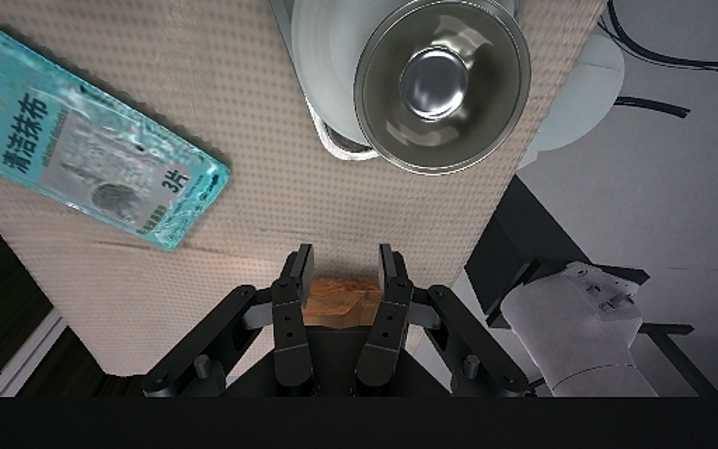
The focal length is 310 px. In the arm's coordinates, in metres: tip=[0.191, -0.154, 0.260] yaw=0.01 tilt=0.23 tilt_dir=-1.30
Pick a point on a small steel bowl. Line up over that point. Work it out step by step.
Small steel bowl: at (464, 94)
Going straight down, the gripper lands at: (341, 144)
Gap right in the picture ≈ 0.117 m
Gap up in the picture ≈ 0.048 m
Picture right, in the arm's axes = (cos(yaw), sin(yaw)) = (cos(0.01), sin(0.01)) = (1.000, 0.010)
Picture up, in the arm's axes = (-sin(yaw), cos(yaw)) = (-0.010, 1.000)
Move = gap right * picture right + gap up * picture up = 0.117 * (1.000, 0.010) + 0.048 * (-0.010, 1.000) = (0.117, 0.049) m
Goal = tip + move = (0.191, -0.154) + (0.117, 0.049) = (0.308, -0.105) m
Length of the move = sqrt(0.117^2 + 0.049^2) = 0.127 m
Already lined up (within 0.02 m)? 0.127 >= 0.02, so no
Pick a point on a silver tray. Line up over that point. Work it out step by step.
Silver tray: at (333, 138)
Going straight down, the gripper lands at: (341, 144)
Gap right in the picture ≈ -0.008 m
Gap up in the picture ≈ 0.007 m
Picture right, in the arm's axes = (cos(yaw), sin(yaw)) = (cos(0.01), sin(0.01)) = (1.000, 0.010)
Picture up, in the arm's axes = (-sin(yaw), cos(yaw)) = (-0.010, 1.000)
Move = gap right * picture right + gap up * picture up = -0.008 * (1.000, 0.010) + 0.007 * (-0.010, 1.000) = (-0.008, 0.007) m
Goal = tip + move = (0.191, -0.154) + (-0.008, 0.007) = (0.183, -0.147) m
Length of the move = sqrt((-0.008)^2 + 0.007^2) = 0.011 m
Already lined up (within 0.02 m)? 0.011 < 0.02, so yes
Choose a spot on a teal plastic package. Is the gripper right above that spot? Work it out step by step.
Teal plastic package: at (39, 150)
Going straight down, the gripper lands at: (341, 144)
Gap right in the picture ≈ -0.289 m
Gap up in the picture ≈ 0.005 m
Picture right, in the arm's axes = (cos(yaw), sin(yaw)) = (cos(0.01), sin(0.01)) = (1.000, 0.010)
Picture up, in the arm's axes = (-sin(yaw), cos(yaw)) = (-0.010, 1.000)
Move = gap right * picture right + gap up * picture up = -0.289 * (1.000, 0.010) + 0.005 * (-0.010, 1.000) = (-0.289, 0.002) m
Goal = tip + move = (0.191, -0.154) + (-0.289, 0.002) = (-0.098, -0.152) m
Length of the move = sqrt((-0.289)^2 + 0.002^2) = 0.289 m
Lined up (within 0.02 m)? 0.289 >= 0.02, so no
